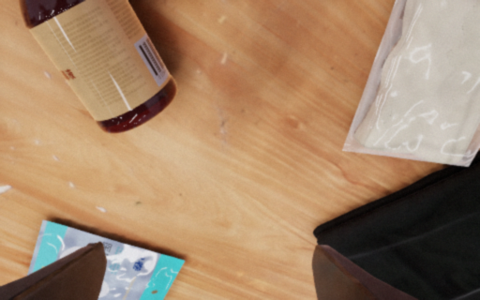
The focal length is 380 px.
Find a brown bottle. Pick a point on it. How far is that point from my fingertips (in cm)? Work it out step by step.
Where the fingertips would meet: at (209, 240), depth ≈ 14.0 cm
Brown bottle: at (103, 58), depth ≈ 16.0 cm
Ahead = object depth - fingertip depth = 16.0 - 14.0 = 2.0 cm
Right of the fingertips ≈ -4.7 cm
Down from the fingertips ≈ -7.3 cm
Total distance = sqrt(ahead^2 + right^2 + down^2) = sqrt(2.0^2 + (-4.7)^2 + (-7.3)^2) = 8.9 cm
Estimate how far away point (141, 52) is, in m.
0.170
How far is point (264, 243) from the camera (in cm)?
28.0
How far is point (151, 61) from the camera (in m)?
0.175
